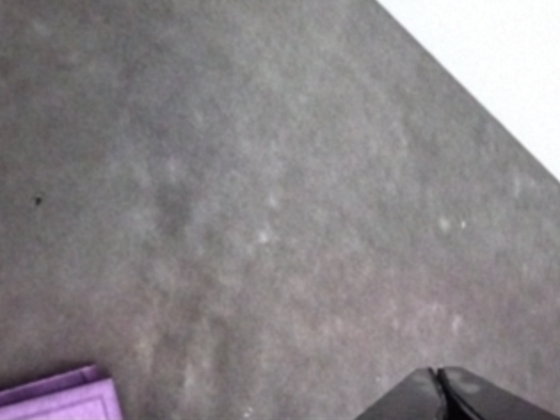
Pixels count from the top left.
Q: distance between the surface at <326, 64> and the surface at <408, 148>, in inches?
~3.3 inches

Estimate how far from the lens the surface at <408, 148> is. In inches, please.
~23.3 inches

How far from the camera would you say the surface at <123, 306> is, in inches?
~16.4 inches

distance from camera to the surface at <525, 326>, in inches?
~24.5 inches

